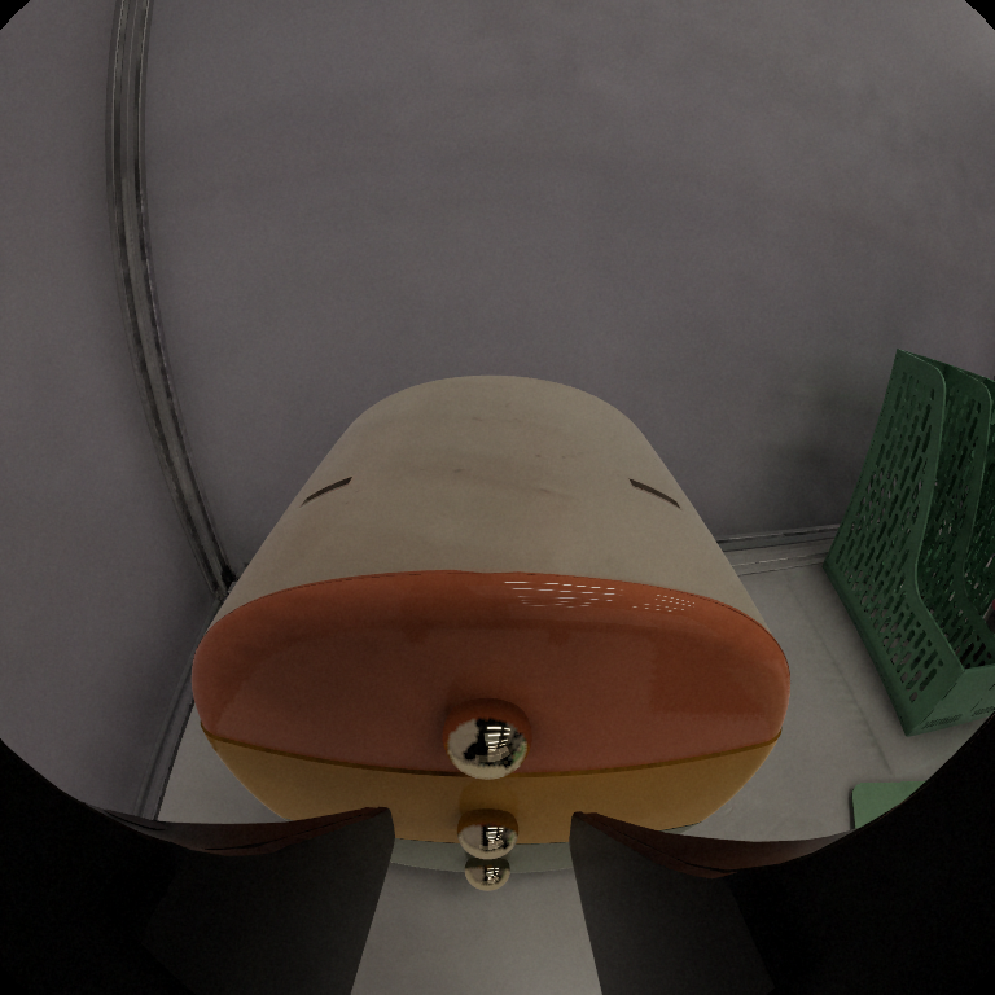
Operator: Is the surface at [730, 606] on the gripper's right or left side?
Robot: Right
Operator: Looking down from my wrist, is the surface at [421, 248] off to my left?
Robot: Yes
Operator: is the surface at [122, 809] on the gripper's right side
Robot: No
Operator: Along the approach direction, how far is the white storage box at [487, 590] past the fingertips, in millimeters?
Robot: Approx. 21 millimeters
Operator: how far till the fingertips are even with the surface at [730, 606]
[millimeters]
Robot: Approx. 28 millimeters
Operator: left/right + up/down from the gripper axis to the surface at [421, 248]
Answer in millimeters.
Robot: 61 millimeters left, 223 millimeters up
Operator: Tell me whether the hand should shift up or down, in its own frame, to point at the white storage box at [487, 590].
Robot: Up
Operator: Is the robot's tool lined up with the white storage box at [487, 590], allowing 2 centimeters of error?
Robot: No
